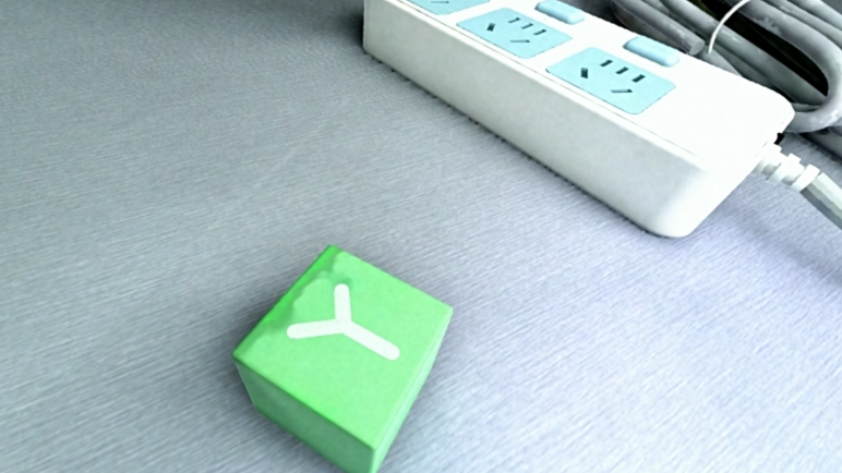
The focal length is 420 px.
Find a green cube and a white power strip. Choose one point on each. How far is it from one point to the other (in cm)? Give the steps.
Green cube: pixel (298, 368), depth ≈ 6.9 cm
White power strip: pixel (671, 147), depth ≈ 12.2 cm
Gap in the image plane ≈ 10.7 cm
Depth gap = 12.2 - 6.9 = 5.3 cm
Total distance = sqrt(gap in the image plane^2 + depth gap^2) = sqrt(10.7^2 + 5.3^2) = 11.9 cm
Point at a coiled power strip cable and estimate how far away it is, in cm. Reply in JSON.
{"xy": [822, 63], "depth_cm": 16.6}
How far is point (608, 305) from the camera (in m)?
0.119
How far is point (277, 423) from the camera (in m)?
0.087
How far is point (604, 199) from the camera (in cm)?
14.5
